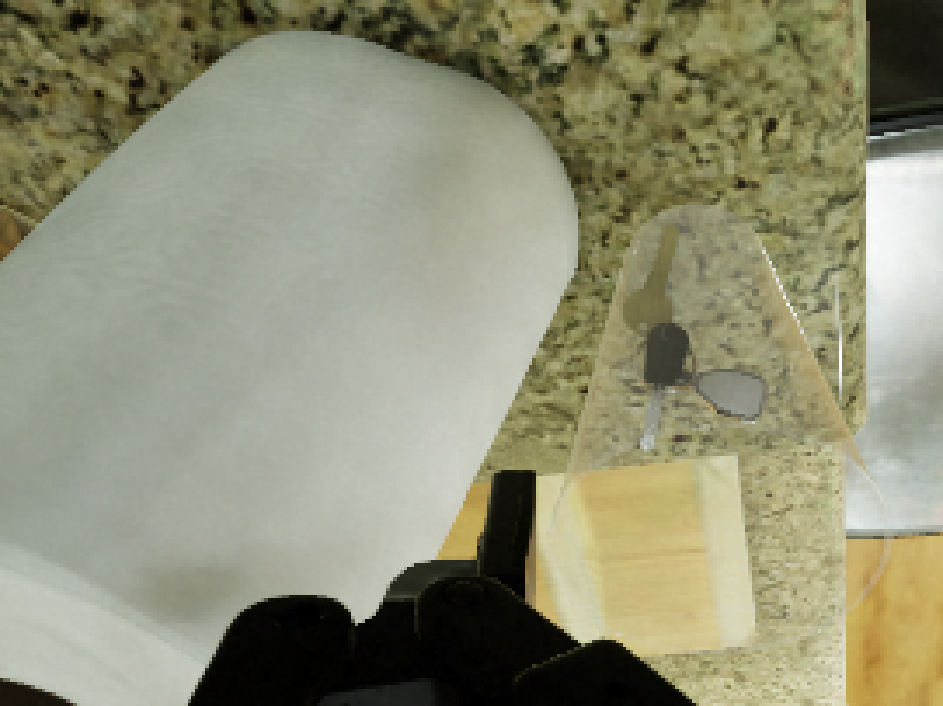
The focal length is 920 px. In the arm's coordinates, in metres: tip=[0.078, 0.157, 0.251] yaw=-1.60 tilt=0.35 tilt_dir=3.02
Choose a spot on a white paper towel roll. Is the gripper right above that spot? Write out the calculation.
White paper towel roll: at (85, 481)
Spot straight below the gripper: (694, 26)
Error right in the picture: about -0.136 m
Error up in the picture: about -0.016 m
Picture right, in the arm's axes = (cos(yaw), sin(yaw)) = (cos(-1.60), sin(-1.60)) = (-0.029, -1.000)
Picture up, in the arm's axes = (-sin(yaw), cos(yaw)) = (1.000, -0.029)
Move = error right * picture right + error up * picture up = -0.136 * (-0.029, -1.000) + (-0.016) * (1.000, -0.029) = (-0.012, 0.136) m
Goal = tip + move = (0.078, 0.157) + (-0.012, 0.136) = (0.066, 0.293) m
Length of the move = sqrt((-0.012)^2 + 0.136^2) = 0.137 m
Lined up (within 0.02 m)? 0.137 >= 0.02, so no
